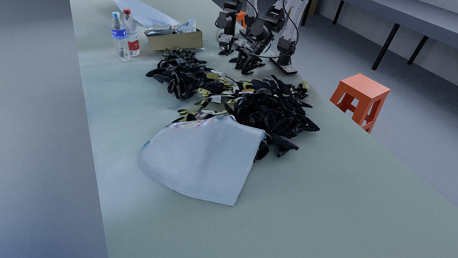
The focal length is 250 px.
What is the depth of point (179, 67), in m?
1.17
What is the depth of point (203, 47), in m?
1.45
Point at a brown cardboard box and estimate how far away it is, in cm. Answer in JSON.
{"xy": [164, 44], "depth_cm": 131.3}
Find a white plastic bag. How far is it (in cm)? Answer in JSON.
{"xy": [177, 151], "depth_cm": 74.9}
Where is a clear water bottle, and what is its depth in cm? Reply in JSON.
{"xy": [122, 44], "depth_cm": 119.2}
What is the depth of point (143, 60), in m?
1.29
